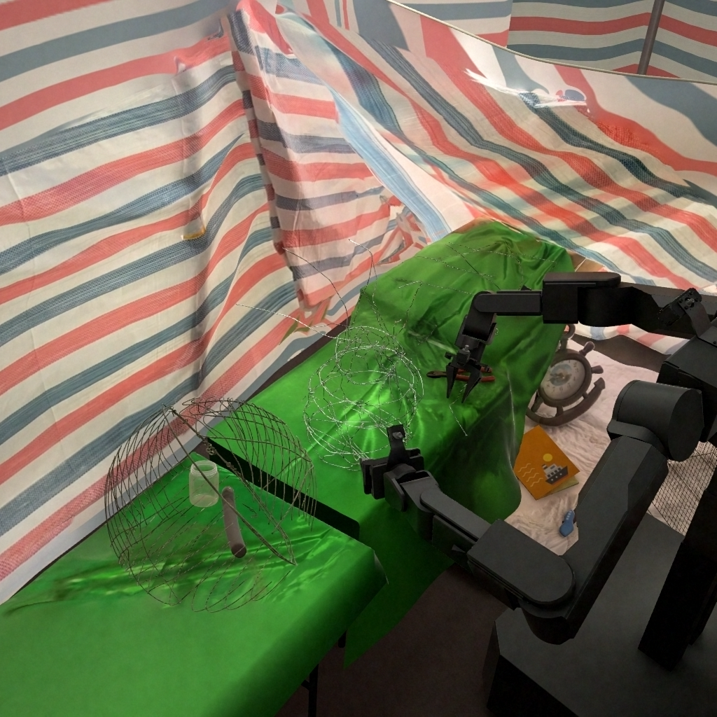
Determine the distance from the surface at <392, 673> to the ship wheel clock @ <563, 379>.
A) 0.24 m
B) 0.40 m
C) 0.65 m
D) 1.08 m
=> D)
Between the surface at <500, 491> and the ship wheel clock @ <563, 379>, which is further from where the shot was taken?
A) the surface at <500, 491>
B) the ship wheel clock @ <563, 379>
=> B)
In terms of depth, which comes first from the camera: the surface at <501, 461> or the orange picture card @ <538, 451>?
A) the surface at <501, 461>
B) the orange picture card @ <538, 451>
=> A)
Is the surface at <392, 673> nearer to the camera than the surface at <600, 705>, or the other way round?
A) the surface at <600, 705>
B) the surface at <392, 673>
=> A)
